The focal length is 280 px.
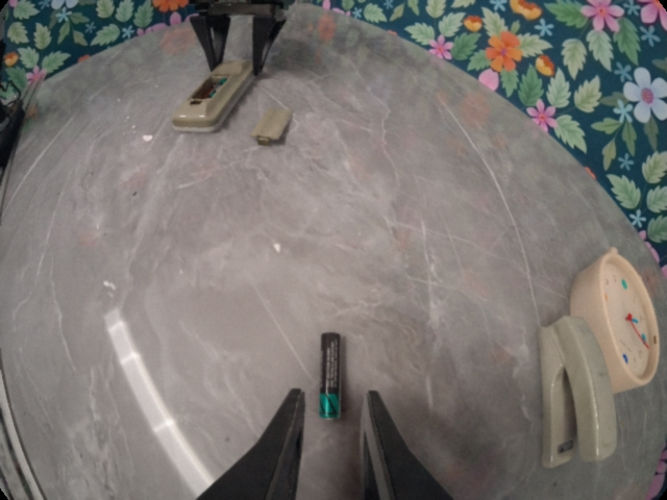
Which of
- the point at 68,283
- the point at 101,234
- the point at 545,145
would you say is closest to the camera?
the point at 68,283

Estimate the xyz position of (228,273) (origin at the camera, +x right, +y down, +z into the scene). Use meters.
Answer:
(-0.061, 0.014, 0.156)

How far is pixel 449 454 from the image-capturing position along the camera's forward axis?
0.383 ft

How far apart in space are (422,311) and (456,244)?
6.2 centimetres

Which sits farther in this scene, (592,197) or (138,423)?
(592,197)

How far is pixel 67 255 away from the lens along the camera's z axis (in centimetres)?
14.1

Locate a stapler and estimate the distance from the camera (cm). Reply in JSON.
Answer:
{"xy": [584, 365], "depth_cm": 11.2}

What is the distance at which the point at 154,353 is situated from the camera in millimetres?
125

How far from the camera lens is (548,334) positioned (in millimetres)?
149

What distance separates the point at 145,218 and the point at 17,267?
0.137 meters

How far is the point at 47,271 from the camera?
13.1cm

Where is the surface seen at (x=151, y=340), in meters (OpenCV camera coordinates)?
(-0.101, 0.050, 0.129)

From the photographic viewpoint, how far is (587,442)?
3.40 inches

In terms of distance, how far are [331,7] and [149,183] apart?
0.739m

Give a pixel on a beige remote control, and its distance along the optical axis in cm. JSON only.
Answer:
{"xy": [233, 70], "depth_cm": 24.8}

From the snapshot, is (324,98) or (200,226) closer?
(200,226)

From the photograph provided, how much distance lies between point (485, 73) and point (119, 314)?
62.6cm

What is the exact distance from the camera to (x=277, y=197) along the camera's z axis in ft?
0.622

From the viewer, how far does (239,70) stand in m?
0.248
